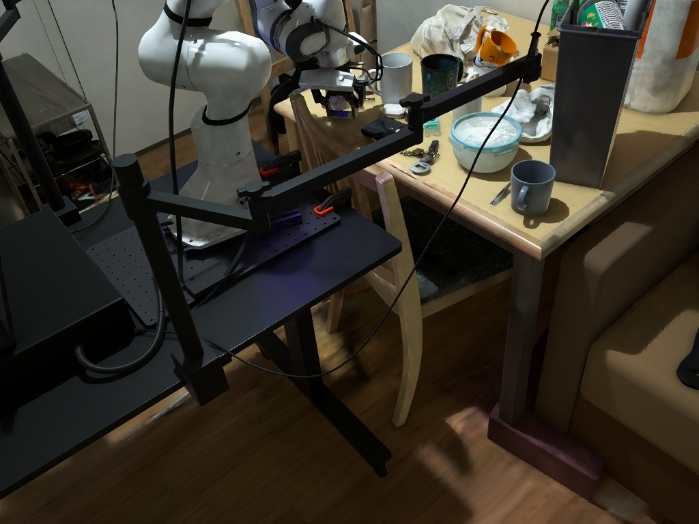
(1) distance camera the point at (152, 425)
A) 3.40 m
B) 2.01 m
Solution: B)
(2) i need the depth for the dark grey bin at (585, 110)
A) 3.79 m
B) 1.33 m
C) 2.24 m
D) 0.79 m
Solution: B)
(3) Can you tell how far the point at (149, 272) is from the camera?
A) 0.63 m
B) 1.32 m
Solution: B)
